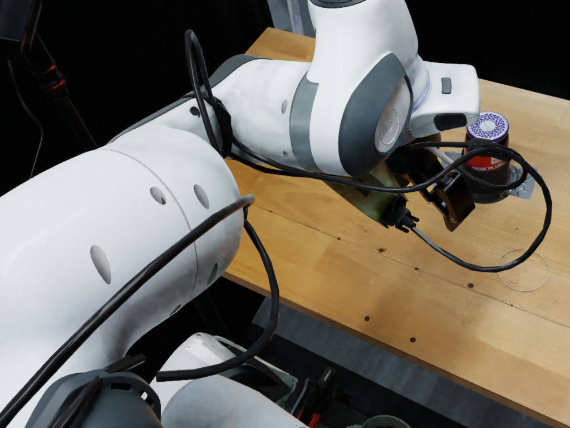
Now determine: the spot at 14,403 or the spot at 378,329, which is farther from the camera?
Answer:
the spot at 378,329
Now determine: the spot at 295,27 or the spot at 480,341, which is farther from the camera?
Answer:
the spot at 295,27
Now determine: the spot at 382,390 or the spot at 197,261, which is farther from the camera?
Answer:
the spot at 382,390
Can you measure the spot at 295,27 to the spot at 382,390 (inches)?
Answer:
41.7 in
